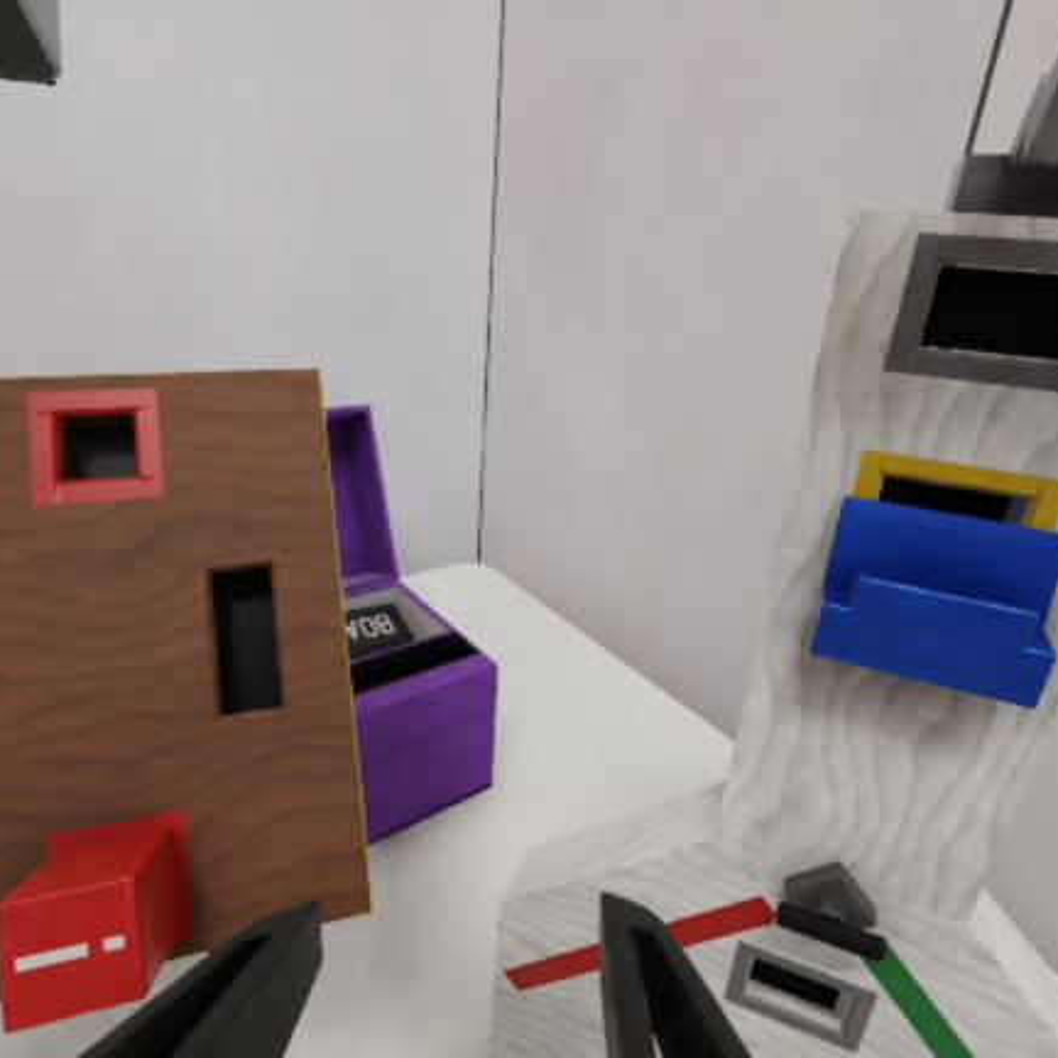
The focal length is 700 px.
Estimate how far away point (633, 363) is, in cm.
52.8
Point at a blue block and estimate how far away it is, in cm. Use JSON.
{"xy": [931, 611], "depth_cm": 13.0}
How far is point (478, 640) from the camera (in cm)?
60.4
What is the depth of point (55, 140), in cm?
44.2
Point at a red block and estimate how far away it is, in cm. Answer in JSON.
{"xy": [55, 929], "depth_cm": 11.9}
